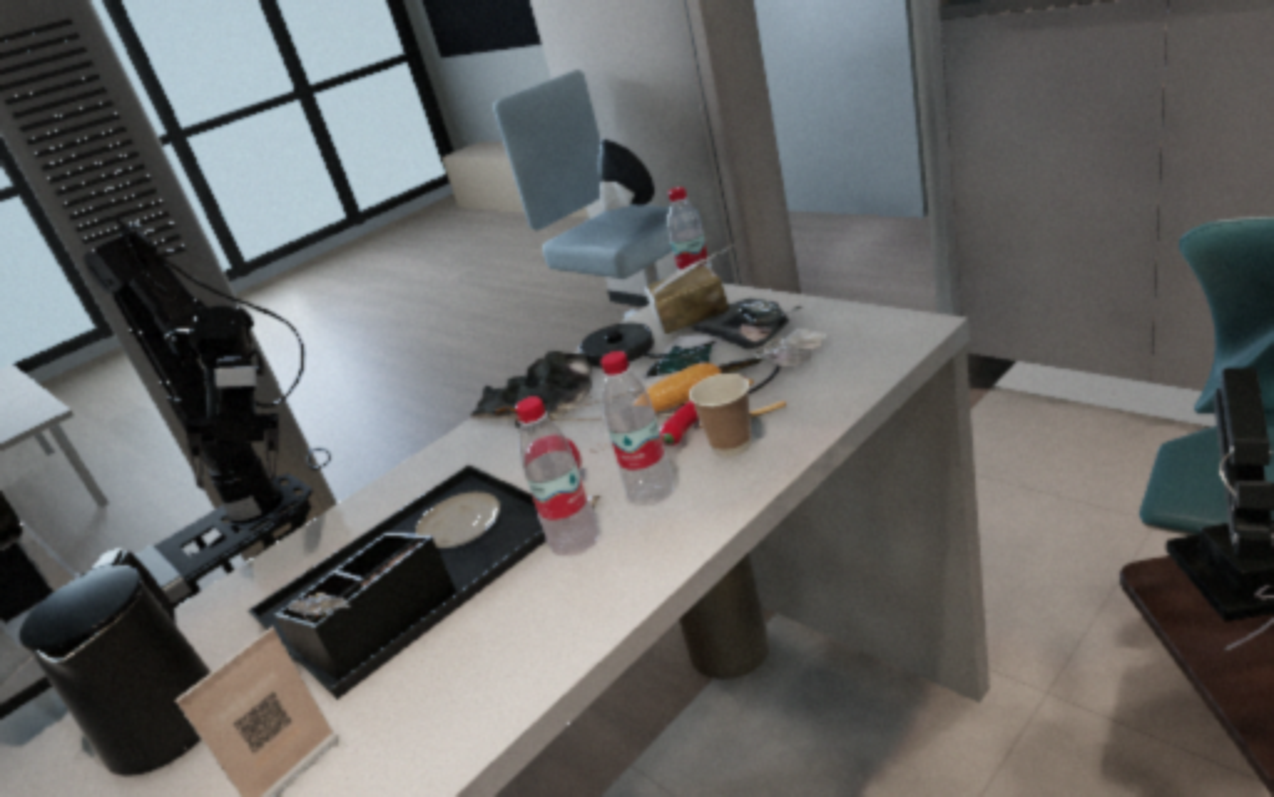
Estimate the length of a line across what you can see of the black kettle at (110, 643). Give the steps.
Physical size ≈ 21.6 cm
Opposite edges: (70, 583), (184, 754)
Size in the image = √((184 - 70)² + (754 - 583)²) = 206 px
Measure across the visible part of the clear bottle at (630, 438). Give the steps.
Physical size ≈ 6.0 cm
Opposite edges: (612, 444), (658, 431)
Size in the image = √((658 - 612)² + (444 - 431)²) = 48 px
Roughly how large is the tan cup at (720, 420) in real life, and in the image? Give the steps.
Physical size ≈ 11.1 cm
Opposite edges: (718, 374), (723, 455)
Size in the image = √((723 - 718)² + (455 - 374)²) = 81 px
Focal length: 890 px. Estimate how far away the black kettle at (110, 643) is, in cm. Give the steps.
Depth = focal length × physical size / size in the image = 890 × 21.6 / 206 = 93.3 cm
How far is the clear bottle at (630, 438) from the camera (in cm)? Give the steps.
Depth = focal length × physical size / size in the image = 890 × 6.0 / 48 = 111.2 cm
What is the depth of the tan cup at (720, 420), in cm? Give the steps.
Depth = focal length × physical size / size in the image = 890 × 11.1 / 81 = 122.0 cm
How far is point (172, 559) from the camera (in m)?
1.40
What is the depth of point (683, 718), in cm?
187.4
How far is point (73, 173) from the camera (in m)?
2.08
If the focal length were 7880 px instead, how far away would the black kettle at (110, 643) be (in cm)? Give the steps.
Depth = focal length × physical size / size in the image = 7880 × 21.6 / 206 = 826.3 cm
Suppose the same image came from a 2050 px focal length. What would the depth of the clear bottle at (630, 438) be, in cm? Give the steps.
Depth = focal length × physical size / size in the image = 2050 × 6.0 / 48 = 256.2 cm
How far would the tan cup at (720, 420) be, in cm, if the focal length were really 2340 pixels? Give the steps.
Depth = focal length × physical size / size in the image = 2340 × 11.1 / 81 = 320.7 cm
